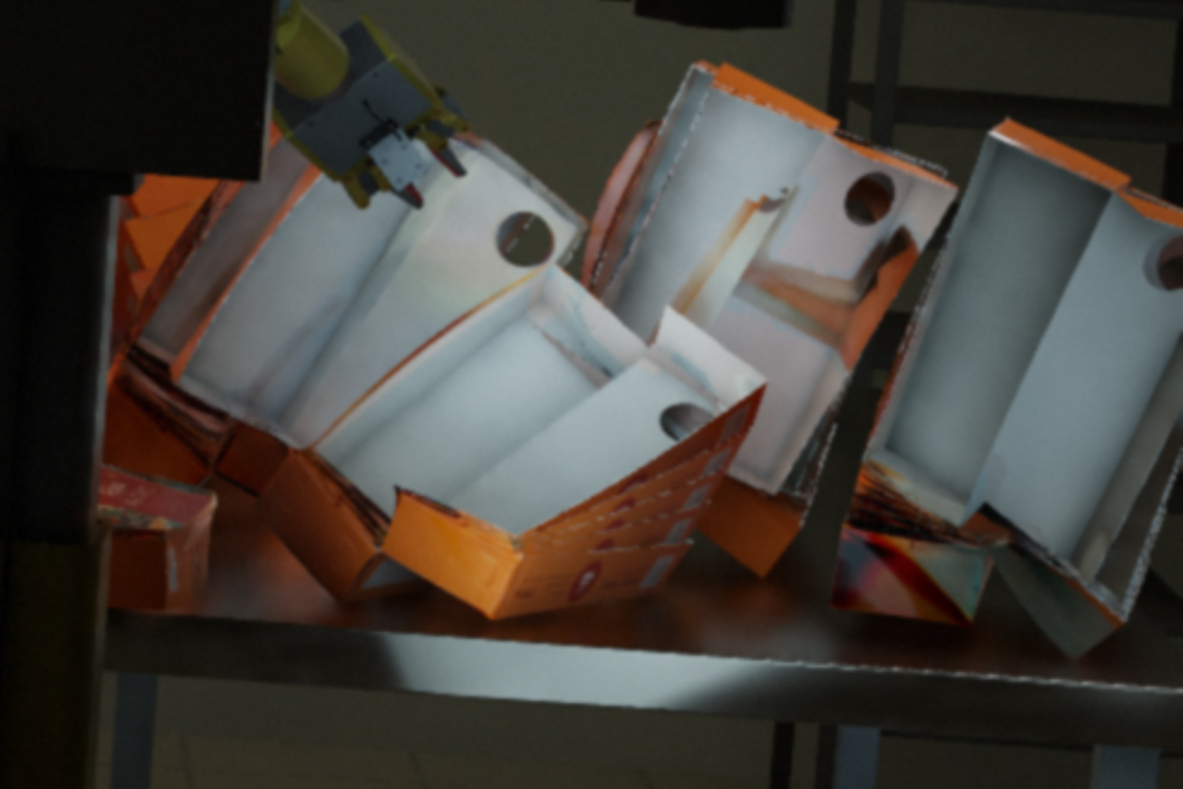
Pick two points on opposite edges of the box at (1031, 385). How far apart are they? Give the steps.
Real span: about 25.3 cm
Endpoints: (966, 531), (1127, 176)
Span in pixels = sqrt((1127 - 966)^2 + (531 - 176)^2) = 390 px
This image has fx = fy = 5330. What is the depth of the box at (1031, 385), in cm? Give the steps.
Distance from the camera = focal length * real span / span in pixels = 5330 * 25.3 / 390 = 345.8 cm
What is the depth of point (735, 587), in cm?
370.7
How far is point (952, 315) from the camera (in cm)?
350.5
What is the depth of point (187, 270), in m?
3.884
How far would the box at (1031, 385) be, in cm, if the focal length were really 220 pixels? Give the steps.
Distance from the camera = focal length * real span / span in pixels = 220 * 25.3 / 390 = 14.3 cm
